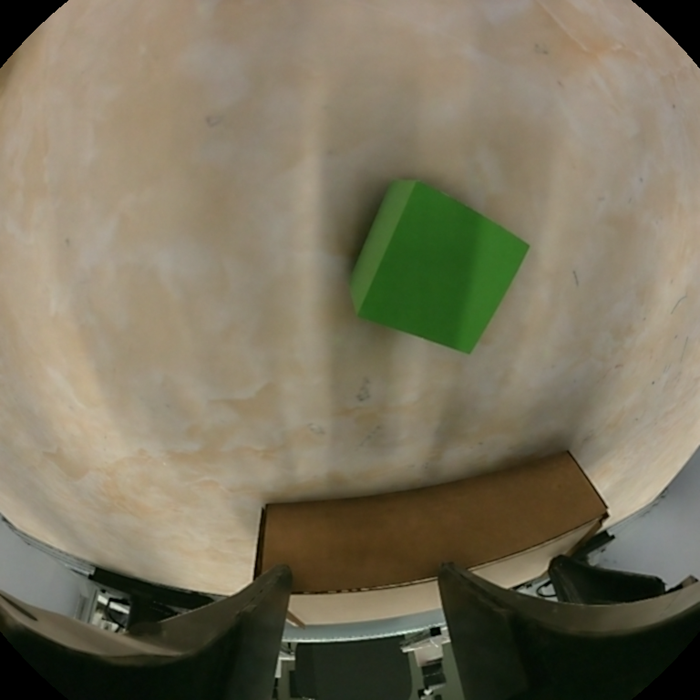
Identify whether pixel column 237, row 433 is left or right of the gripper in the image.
Left.
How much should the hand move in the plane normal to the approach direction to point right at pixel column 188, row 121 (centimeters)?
4.9 cm to the left, then 14.7 cm up.
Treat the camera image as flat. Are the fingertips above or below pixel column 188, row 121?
Below.
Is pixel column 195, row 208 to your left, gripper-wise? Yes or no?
Yes.
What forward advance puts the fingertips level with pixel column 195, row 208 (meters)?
Approximately 0.014 m.
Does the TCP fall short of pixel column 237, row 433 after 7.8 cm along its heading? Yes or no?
No.
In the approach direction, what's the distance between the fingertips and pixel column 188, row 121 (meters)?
Approximately 0.009 m.
